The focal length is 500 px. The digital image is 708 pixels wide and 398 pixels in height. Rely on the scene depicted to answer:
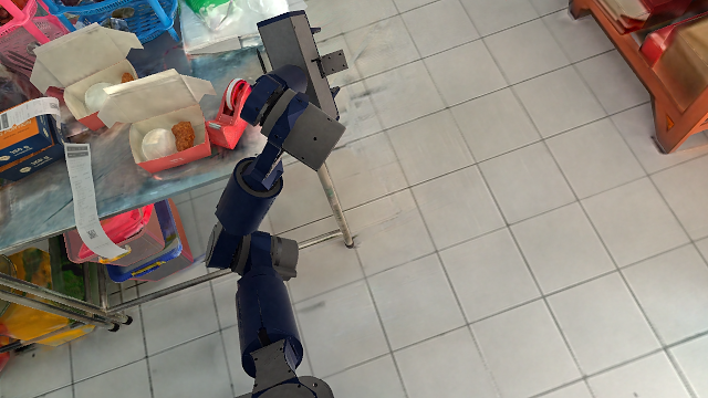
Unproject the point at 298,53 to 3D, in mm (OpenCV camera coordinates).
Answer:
(-68, -178, 607)

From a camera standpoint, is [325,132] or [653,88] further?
[653,88]

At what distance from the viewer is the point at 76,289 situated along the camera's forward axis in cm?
182.3

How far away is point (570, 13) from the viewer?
231.9cm

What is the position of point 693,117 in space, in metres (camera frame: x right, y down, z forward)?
(1.232, -0.295, 1.804)

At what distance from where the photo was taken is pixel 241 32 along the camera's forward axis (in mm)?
1375

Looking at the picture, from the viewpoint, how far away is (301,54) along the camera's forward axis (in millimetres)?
607

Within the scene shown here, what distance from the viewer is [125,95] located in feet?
3.786

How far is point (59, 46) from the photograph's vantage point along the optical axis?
1222 millimetres

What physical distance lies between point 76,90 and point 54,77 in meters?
0.061

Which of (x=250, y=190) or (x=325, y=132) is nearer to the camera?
(x=325, y=132)

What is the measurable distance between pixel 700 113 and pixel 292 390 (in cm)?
189.4

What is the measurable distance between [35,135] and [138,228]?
0.475 metres

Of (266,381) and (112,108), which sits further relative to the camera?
(112,108)

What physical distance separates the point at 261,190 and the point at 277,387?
8.40 inches

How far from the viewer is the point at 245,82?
48.56 inches

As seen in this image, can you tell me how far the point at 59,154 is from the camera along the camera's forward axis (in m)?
1.274
